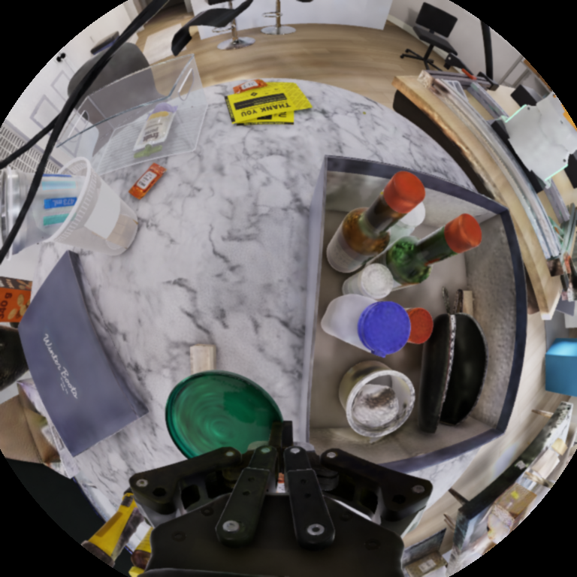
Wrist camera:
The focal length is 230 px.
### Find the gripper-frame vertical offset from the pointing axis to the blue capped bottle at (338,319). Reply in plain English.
Relative to where the jaws point in the wrist view, the blue capped bottle at (338,319) is 80 millimeters up.

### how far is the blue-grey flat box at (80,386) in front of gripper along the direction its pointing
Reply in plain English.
In the pointing direction, the distance still to close between the jaws and the blue-grey flat box at (80,386) is 104 millimeters.

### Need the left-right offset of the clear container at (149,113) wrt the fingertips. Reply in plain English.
The TCP must translate sideways to align with the clear container at (149,113), by 190 millimeters left.

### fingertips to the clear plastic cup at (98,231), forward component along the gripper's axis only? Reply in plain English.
The gripper's remaining advance to be level with the clear plastic cup at (98,231) is 51 millimeters.

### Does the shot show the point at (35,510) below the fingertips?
Yes.

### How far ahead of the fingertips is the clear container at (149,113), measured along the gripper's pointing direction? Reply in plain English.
The axial distance from the jaws to the clear container at (149,113) is 30 millimeters.

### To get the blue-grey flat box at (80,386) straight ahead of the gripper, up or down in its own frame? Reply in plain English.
To aim directly at the blue-grey flat box at (80,386), the end effector must shift, in its own frame, down.

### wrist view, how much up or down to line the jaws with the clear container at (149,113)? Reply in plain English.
To line the gripper up with the clear container at (149,113) in its own frame, it must move 351 millimeters up.

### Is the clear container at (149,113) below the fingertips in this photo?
No.

